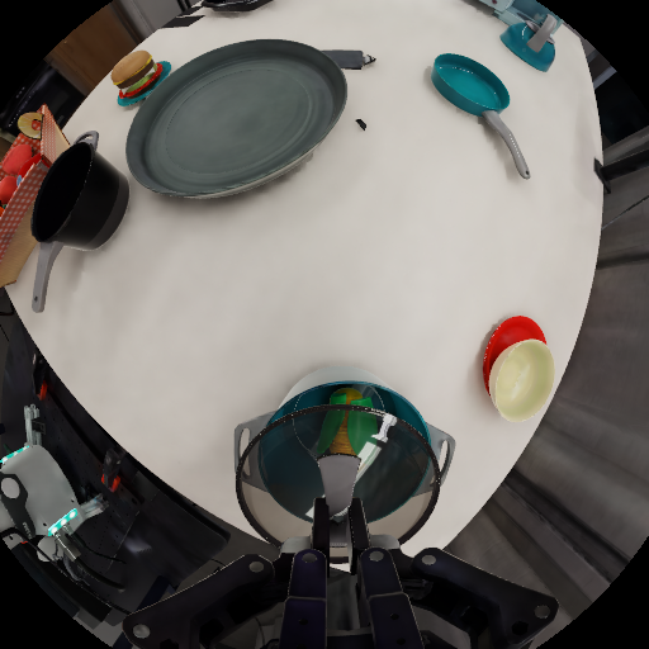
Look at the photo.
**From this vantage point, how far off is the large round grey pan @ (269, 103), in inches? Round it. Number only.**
9

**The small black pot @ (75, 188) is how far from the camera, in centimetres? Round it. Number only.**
20

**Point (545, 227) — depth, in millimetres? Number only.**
230

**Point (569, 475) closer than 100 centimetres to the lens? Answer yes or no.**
Yes.

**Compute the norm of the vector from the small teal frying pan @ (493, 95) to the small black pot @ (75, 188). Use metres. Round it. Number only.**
0.58

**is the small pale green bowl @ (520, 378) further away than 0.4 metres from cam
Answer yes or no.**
No.

